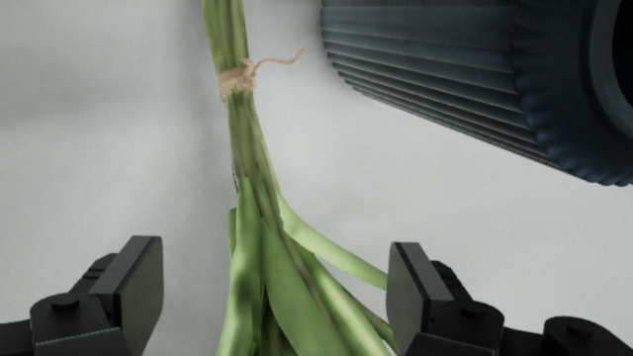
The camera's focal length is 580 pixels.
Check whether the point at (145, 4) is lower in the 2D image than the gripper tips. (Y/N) N
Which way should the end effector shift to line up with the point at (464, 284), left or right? right
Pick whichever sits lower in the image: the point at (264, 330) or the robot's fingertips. the point at (264, 330)
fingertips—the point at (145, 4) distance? roughly 19.8 cm
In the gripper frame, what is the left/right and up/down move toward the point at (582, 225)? right: 21.3 cm, down: 7.4 cm
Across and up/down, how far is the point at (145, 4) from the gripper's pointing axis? left: 6.9 cm, up: 7.5 cm
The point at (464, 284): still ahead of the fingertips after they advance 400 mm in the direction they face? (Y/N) N
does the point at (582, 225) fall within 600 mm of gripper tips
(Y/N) Y
